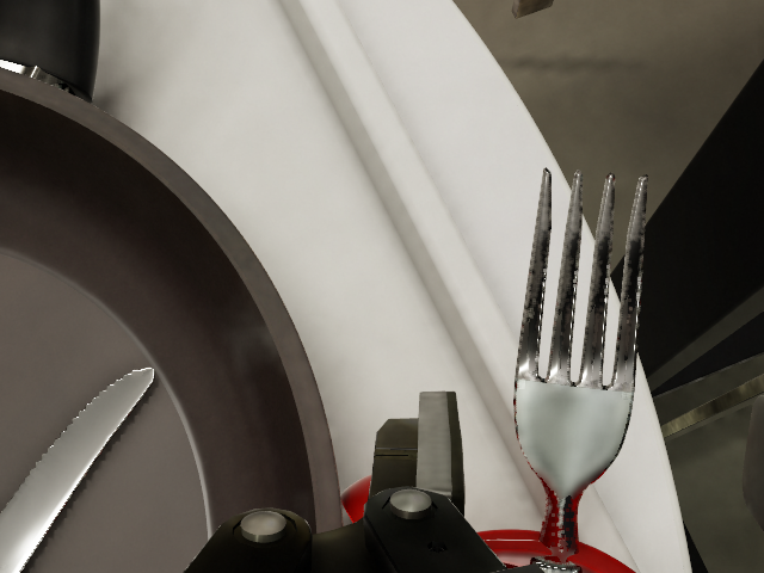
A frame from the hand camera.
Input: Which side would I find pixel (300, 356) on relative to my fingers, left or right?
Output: left
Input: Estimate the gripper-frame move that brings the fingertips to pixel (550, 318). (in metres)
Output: right by 0.014 m, down by 0.028 m and forward by 0.146 m
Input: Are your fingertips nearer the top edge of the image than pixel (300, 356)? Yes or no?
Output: no
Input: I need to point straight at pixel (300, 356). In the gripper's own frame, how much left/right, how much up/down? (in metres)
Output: left by 0.064 m and down by 0.016 m
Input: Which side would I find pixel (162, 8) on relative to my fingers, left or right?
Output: left
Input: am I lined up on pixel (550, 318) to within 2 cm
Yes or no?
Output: no
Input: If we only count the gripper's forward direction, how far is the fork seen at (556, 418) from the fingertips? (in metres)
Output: 0.024 m
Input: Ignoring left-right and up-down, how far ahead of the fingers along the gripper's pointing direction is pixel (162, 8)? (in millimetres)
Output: 208 mm
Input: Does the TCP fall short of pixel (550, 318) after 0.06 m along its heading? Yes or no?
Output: yes
